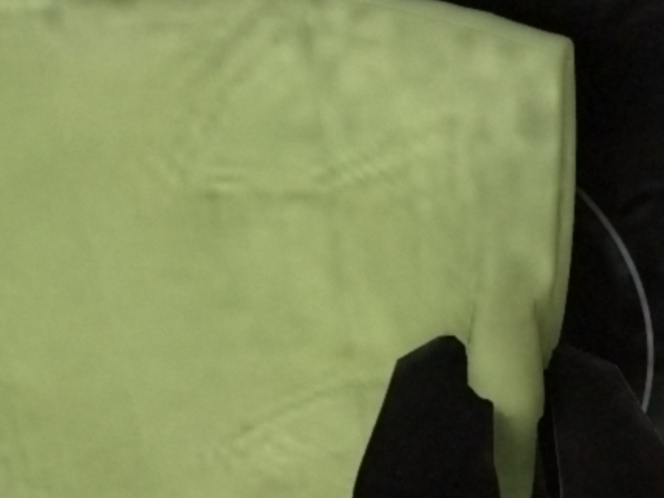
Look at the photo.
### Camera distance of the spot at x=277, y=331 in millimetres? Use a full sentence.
From the viewpoint of this photo, the spot at x=277, y=331 is 183 mm away.

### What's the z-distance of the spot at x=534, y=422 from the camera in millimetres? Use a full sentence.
By my estimate, the spot at x=534, y=422 is 140 mm from the camera.

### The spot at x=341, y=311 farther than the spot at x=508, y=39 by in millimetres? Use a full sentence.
From the viewpoint, the spot at x=341, y=311 is farther than the spot at x=508, y=39 by approximately 34 mm.

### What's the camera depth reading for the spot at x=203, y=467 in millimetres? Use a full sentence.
The image puts the spot at x=203, y=467 at a depth of 198 mm.

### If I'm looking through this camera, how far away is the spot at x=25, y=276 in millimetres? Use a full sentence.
Along the camera's viewing axis, the spot at x=25, y=276 is 181 mm out.

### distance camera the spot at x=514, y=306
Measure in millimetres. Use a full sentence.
Looking through the camera, the spot at x=514, y=306 is about 144 mm away.

